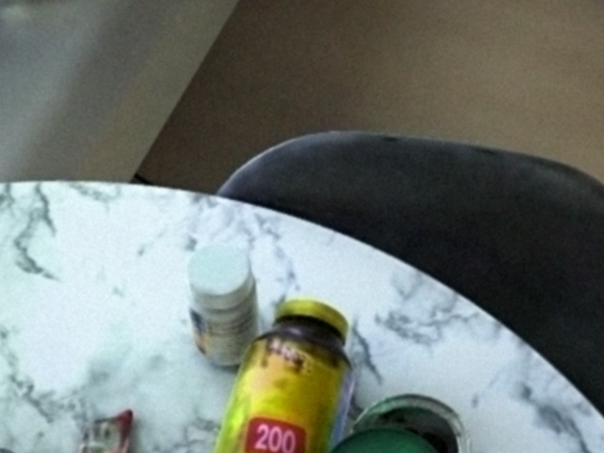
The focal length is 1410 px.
- the yellow bottle near <280, 399> distance from viewpoint: 97.0 centimeters.
- the spot at pixel <66, 278> distance from viewpoint: 113.5 centimeters.
- the sachet near <99, 438> distance from viewpoint: 103.8 centimeters.
- the spot at pixel <119, 277> distance from viewpoint: 113.4 centimeters.
- the spot at pixel <312, 194> distance from viewpoint: 117.0 centimeters.
